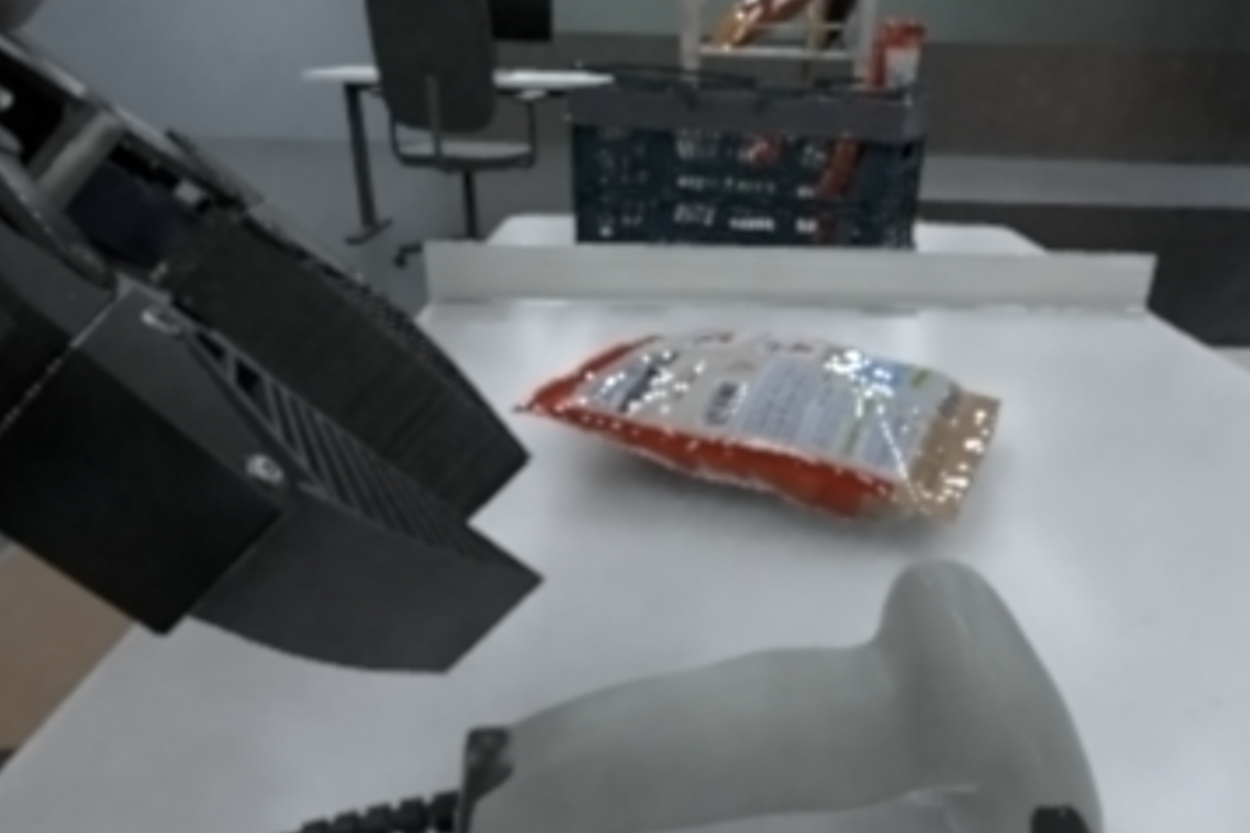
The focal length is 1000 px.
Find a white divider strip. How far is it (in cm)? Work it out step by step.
Location: (789, 267)
Opposite edges: (427, 272), (1147, 283)
Size in pixels = √((1147 − 427)² + (283 − 272)²) = 720 px
True size ≈ 59.8 cm
Depth = focal length × true size ÷ size in pixels = 1000 × 59.8 ÷ 720 = 83.1 cm
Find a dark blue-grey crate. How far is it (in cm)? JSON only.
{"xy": [758, 103], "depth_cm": 83.2}
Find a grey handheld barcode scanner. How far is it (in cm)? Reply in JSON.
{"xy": [971, 691], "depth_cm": 22.2}
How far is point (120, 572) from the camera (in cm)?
13.0
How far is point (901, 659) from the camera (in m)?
0.236
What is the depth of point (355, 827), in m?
0.234
